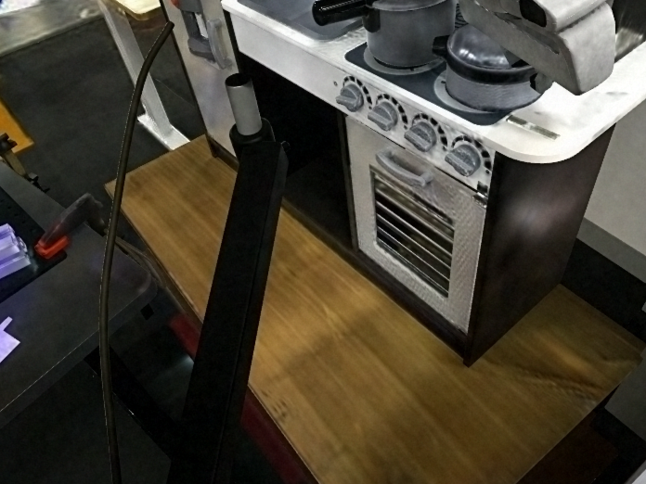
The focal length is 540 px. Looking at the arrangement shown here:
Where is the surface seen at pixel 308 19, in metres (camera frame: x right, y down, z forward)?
(-0.027, -0.414, 1.005)

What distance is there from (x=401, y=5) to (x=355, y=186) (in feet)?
1.204

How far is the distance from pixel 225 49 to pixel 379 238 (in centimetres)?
47.7

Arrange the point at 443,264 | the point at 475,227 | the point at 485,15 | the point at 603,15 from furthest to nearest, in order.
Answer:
the point at 443,264 → the point at 475,227 → the point at 485,15 → the point at 603,15

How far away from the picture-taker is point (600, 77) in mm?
495

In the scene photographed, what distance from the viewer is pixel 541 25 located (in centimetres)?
46.5

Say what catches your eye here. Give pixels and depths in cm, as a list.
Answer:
- pot (404, 49): 70.1 cm
- hob knob (417, 133): 71.2 cm
- small flat bar (510, 120): 62.2 cm

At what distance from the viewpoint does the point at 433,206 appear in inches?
31.52

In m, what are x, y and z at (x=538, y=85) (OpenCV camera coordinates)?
(0.232, -0.168, 0.580)

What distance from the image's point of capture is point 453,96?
659 mm

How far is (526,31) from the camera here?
0.527 metres

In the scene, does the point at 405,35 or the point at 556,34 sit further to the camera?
the point at 405,35

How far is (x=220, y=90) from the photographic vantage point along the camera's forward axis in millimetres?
1194

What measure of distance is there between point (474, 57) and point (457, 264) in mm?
306

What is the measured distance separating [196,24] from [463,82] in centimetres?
72.1

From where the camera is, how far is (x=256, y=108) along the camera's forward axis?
1.088 feet

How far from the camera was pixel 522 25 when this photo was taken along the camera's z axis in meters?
0.527

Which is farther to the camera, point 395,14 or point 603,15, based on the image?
point 395,14
